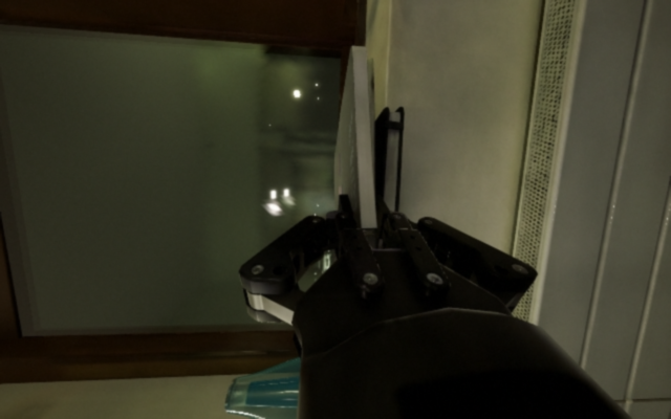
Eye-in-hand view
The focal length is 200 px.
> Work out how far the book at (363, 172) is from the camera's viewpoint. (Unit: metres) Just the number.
0.124
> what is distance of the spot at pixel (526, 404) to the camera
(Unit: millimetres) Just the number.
29
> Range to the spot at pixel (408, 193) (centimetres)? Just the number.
25.4
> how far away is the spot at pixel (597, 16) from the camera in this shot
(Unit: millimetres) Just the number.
196
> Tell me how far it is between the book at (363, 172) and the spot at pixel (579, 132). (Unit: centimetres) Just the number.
26.2
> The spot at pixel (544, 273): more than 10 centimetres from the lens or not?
yes
